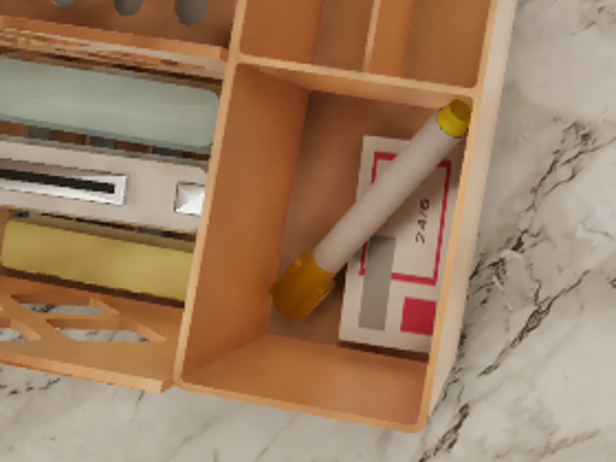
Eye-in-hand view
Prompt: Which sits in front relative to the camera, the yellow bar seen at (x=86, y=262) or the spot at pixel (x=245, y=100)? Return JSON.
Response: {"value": "spot at pixel (x=245, y=100)"}

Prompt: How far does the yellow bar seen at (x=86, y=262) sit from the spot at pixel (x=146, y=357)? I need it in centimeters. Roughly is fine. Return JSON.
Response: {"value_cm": 7}

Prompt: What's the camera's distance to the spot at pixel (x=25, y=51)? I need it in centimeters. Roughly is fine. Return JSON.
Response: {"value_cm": 35}

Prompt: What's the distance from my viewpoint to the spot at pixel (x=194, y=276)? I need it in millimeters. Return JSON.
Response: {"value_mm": 251}

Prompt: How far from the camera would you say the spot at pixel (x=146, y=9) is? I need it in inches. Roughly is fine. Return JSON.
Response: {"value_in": 14}

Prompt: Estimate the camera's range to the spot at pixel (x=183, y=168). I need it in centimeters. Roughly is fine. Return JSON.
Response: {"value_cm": 32}

